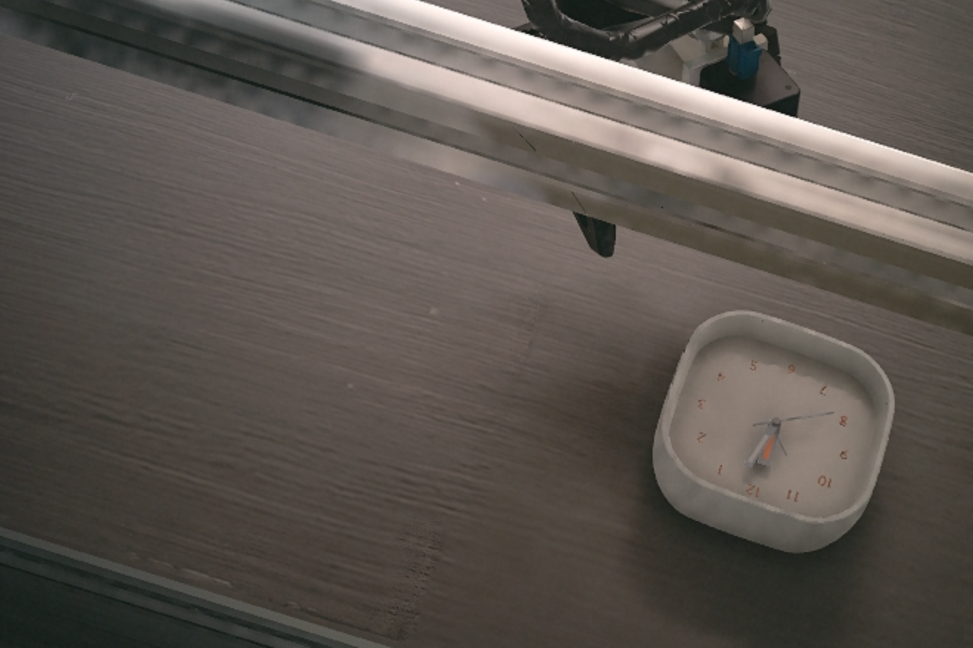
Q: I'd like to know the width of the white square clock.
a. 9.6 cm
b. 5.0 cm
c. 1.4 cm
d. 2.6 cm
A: a.
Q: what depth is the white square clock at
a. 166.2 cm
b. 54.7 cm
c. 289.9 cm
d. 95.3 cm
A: d.
